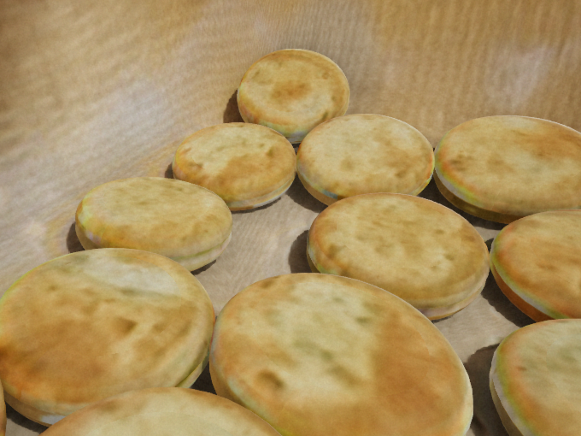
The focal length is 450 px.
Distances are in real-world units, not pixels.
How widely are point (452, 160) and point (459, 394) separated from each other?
7.41 inches

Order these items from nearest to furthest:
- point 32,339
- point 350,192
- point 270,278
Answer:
point 32,339
point 270,278
point 350,192

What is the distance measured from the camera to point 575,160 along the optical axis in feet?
1.00

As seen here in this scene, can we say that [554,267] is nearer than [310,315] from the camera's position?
No

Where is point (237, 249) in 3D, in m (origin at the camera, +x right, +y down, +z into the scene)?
(-0.033, 0.020, 0.279)

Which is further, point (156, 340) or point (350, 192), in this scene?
point (350, 192)

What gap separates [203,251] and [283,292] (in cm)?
6.3

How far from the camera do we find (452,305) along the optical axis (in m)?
0.23

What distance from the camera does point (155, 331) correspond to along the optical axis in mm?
165

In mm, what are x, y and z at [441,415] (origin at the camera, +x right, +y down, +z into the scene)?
(47, 62, 149)

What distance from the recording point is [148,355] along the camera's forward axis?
15.4 cm

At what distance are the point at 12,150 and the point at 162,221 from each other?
4.57 inches

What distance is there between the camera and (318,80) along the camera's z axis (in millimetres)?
374

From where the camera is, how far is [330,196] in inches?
12.02

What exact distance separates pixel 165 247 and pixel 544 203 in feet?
0.73

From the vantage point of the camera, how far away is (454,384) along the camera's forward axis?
16.1 centimetres

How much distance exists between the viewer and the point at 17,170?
26.4 cm
